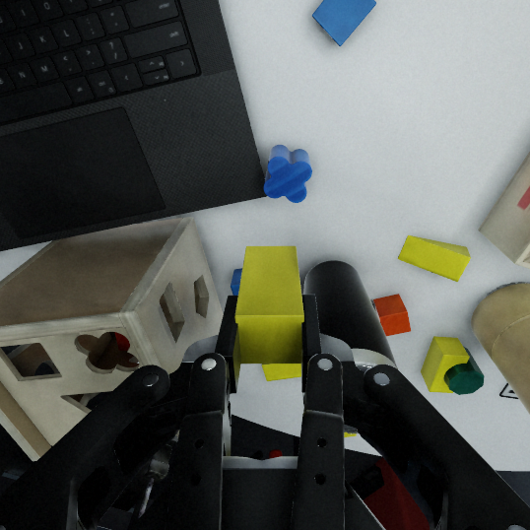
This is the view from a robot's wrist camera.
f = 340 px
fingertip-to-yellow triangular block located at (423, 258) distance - 229 mm
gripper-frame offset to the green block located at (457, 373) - right 195 mm, down 200 mm, forward 133 mm
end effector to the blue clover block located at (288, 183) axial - 133 mm
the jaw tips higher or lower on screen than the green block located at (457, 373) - higher
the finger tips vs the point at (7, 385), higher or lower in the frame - higher
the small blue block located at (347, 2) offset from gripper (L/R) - right 49 mm
